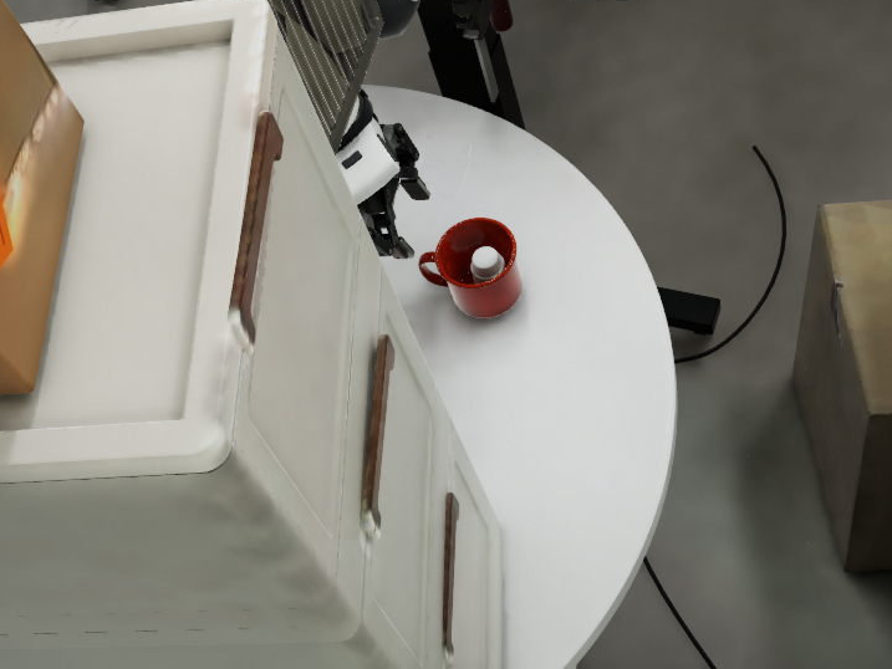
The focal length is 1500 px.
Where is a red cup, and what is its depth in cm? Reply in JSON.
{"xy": [455, 266], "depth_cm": 170.6}
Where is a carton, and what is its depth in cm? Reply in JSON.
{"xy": [857, 358], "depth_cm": 184.6}
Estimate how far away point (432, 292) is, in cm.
172.4
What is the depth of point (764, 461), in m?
2.307
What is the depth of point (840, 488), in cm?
209.5
